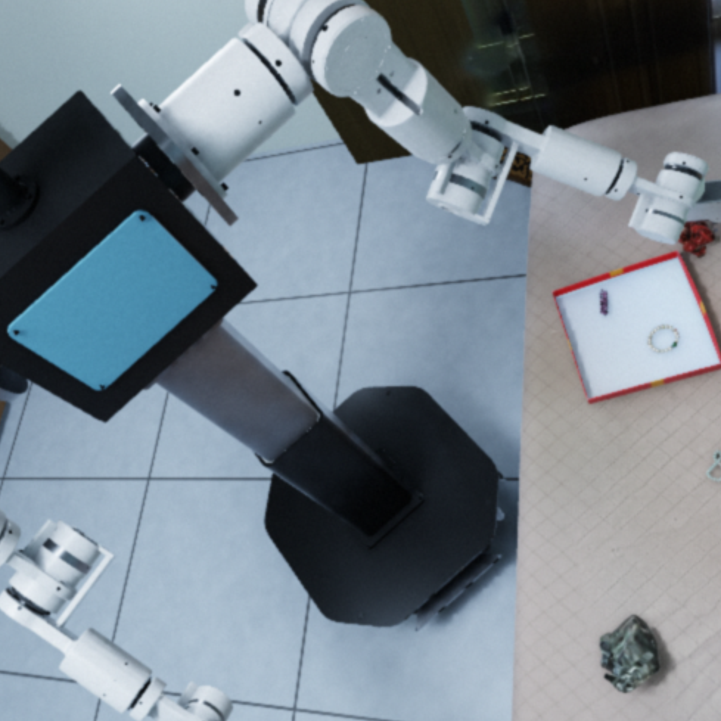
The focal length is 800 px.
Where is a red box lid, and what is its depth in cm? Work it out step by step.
Position in the image: (637, 308)
Edge pixels: (572, 350), (704, 307)
Span in pixels = √((704 − 572)² + (350 − 307)²) = 139 px
Physical span ≈ 26.8 cm
Distance from the camera = focal length × physical span ÷ span in pixels = 800 × 26.8 ÷ 139 = 154.2 cm
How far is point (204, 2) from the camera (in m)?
2.317
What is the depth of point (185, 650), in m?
2.199
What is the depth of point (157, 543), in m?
2.380
